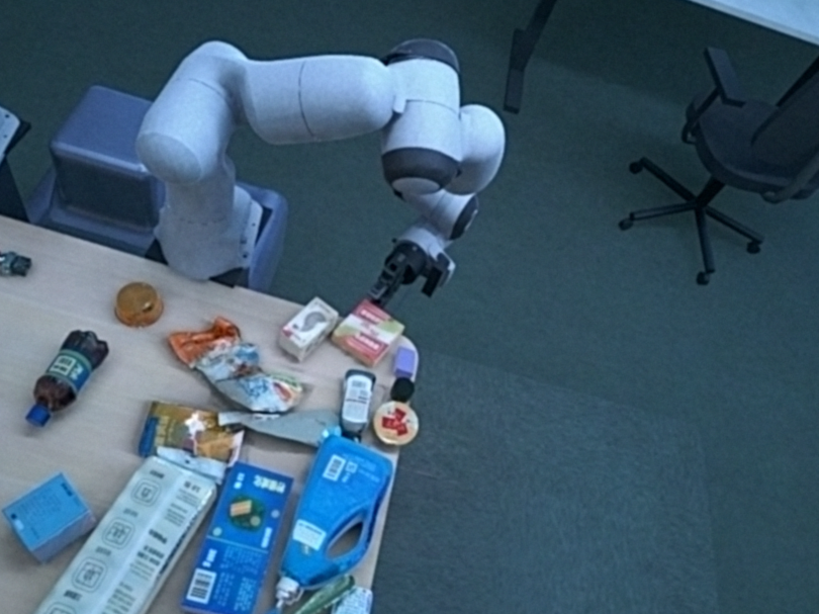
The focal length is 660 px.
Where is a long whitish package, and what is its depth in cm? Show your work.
Location: (103, 610)
Opposite edges: (82, 547), (156, 594)
Span in the image = sqrt((156 - 82)^2 + (594 - 547)^2) = 88 px
Actual span ≈ 11.6 cm
Distance = focal length * actual span / span in the image = 660 * 11.6 / 88 = 87.0 cm
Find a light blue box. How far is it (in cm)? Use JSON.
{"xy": [47, 510], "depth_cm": 87.9}
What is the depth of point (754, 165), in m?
2.282
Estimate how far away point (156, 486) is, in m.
0.929
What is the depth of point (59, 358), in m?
1.007
